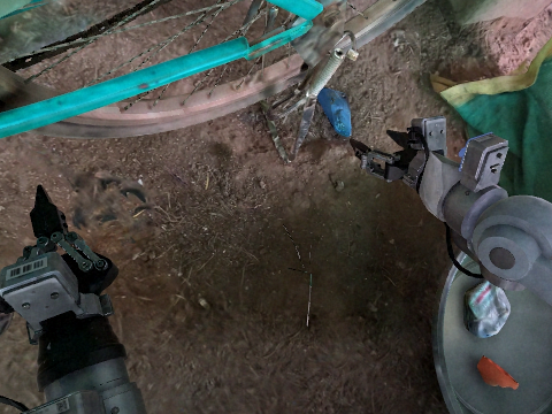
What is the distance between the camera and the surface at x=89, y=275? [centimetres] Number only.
37.1
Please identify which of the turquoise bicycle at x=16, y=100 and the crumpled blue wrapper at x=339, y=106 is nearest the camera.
turquoise bicycle
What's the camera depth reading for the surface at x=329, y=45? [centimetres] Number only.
37.7
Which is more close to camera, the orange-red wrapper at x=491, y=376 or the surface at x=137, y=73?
surface at x=137, y=73
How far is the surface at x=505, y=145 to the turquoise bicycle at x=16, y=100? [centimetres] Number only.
48.5
